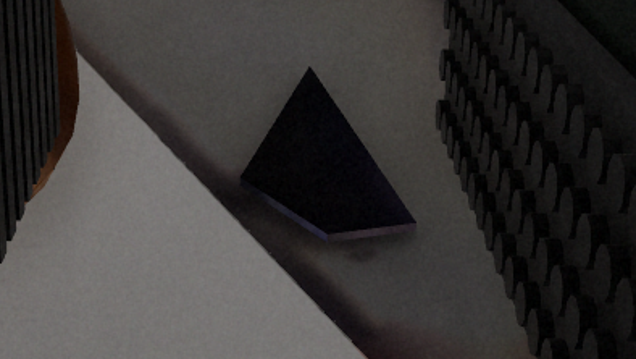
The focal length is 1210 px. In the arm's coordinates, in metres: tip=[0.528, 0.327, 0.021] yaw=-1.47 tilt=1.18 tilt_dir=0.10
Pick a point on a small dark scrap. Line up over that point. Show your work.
Small dark scrap: pixel (313, 147)
Going straight down, the gripper lands at: (243, 281)
Gap right in the image ≈ 0.009 m
Gap up in the image ≈ 0.021 m
Image right, in the arm's axes = (cos(yaw), sin(yaw)) = (cos(-1.47), sin(-1.47)) = (0.101, -0.995)
Image up, in the arm's axes = (-sin(yaw), cos(yaw)) = (0.995, 0.101)
Move = gap right * image right + gap up * image up = 0.009 * (0.101, -0.995) + 0.021 * (0.995, 0.101) = (0.022, -0.007) m
New position = tip + move = (0.528, 0.327) + (0.022, -0.007) = (0.550, 0.320) m
Distance to move = sqrt(0.022^2 + (-0.007)^2) = 0.023 m
Lined up before moving (within 0.02 m)? 0.023 >= 0.02, so no
